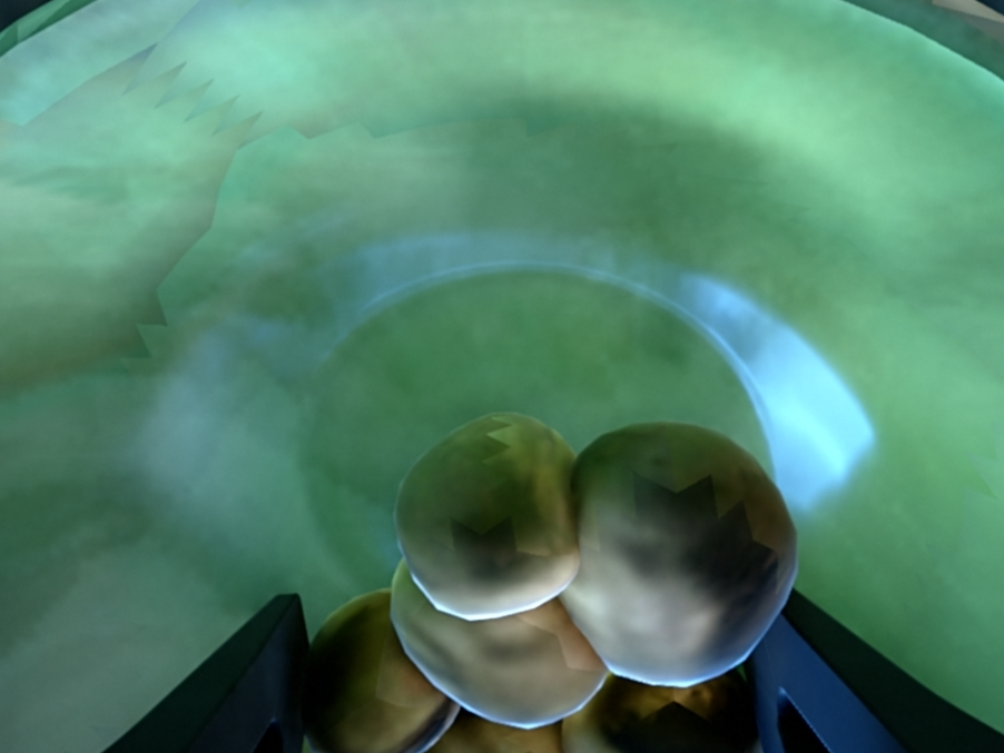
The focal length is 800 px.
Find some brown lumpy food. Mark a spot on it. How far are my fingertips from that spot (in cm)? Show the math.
Where the fingertips would meet: pixel (525, 616), depth ≈ 10.8 cm
Brown lumpy food: pixel (576, 685), depth ≈ 8.9 cm
Ahead = object depth - fingertip depth = 8.9 - 10.8 = -1.9 cm
Right of the fingertips ≈ 0.6 cm
Down from the fingertips ≈ 0.0 cm
Distance = √(ahead² + right² + down²) = √((-1.9)² + 0.6² + 0.0²) = 2.0 cm
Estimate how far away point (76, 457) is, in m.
0.114
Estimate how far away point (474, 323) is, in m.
0.125
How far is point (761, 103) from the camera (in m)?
0.083
